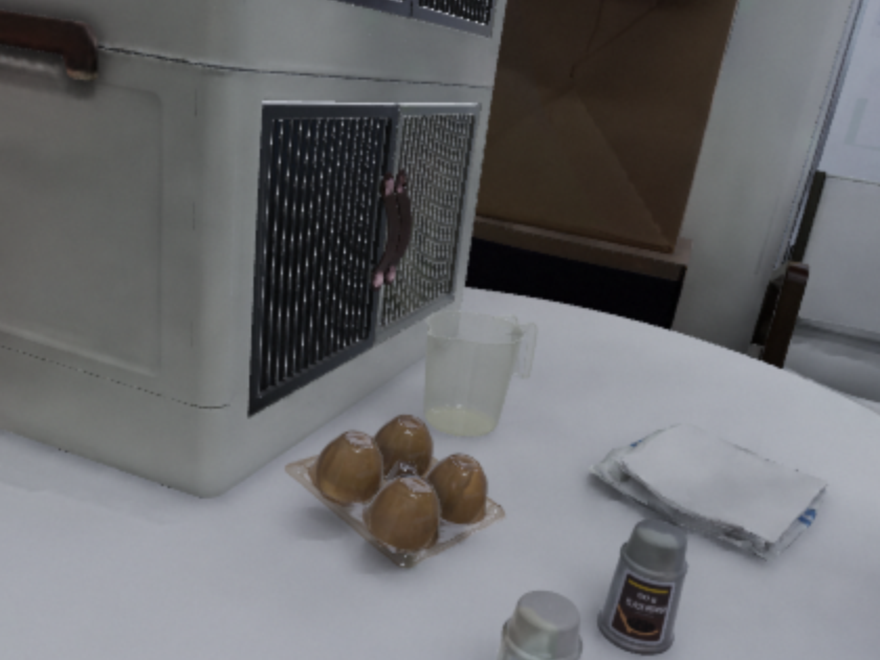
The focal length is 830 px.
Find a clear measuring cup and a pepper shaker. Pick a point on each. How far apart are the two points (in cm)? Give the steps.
Clear measuring cup: at (453, 382), depth ≈ 67.0 cm
Pepper shaker: at (646, 552), depth ≈ 45.1 cm
Gap in the image plane ≈ 14.2 cm
Depth gap = 67.0 − 45.1 = 21.9 cm
Distance = √(gap in the image plane² + depth gap²) = √(14.2² + 21.9²) = 26.1 cm
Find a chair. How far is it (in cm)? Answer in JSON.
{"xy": [839, 254], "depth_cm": 170.5}
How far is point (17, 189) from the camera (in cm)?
52.8
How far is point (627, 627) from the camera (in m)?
0.46
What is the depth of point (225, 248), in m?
0.49
